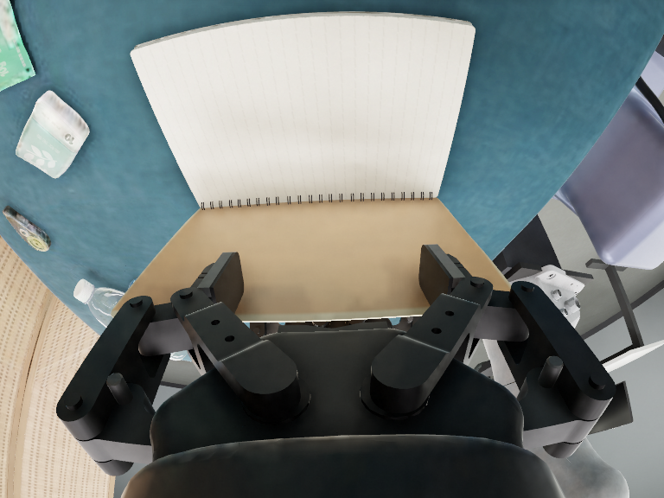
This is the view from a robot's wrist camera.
| point (x=41, y=55) distance from viewpoint (centimeters) | 13.0 |
| closer: point (x=514, y=244) or point (x=10, y=314) | point (x=514, y=244) |
| farthest of point (x=290, y=261) and point (x=501, y=163) | point (x=501, y=163) |
